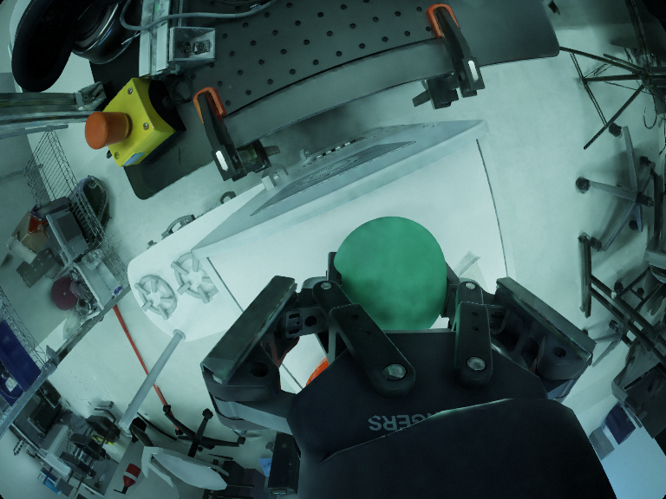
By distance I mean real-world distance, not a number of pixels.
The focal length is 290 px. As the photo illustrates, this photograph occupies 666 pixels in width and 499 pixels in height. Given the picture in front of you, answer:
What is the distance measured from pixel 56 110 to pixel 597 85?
5.759 feet

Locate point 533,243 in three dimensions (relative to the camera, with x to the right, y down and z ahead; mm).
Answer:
(920, -26, 1083)

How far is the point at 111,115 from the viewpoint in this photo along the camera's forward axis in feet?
0.63

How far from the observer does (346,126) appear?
0.93 meters

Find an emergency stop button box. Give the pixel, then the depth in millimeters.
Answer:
(138, 124), 225 millimeters

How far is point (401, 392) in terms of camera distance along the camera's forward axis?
0.07 metres

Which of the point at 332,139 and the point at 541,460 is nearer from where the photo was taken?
the point at 541,460

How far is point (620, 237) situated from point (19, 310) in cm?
313.2

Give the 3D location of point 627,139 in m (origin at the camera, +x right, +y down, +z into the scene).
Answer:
(1.400, -0.526, 0.755)

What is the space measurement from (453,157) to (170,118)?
0.29 metres

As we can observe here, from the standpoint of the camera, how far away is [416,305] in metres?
0.12

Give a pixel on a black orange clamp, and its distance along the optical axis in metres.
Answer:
[238,167], 0.270 metres

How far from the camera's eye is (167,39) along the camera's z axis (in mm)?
196

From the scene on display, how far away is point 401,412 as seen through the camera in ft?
0.21

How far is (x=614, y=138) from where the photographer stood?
2.763 ft

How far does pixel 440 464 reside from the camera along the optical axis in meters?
0.03

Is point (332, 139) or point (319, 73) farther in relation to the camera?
point (332, 139)

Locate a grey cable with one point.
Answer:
(166, 17)

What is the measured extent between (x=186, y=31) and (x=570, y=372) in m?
0.39

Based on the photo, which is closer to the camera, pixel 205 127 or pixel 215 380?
pixel 215 380
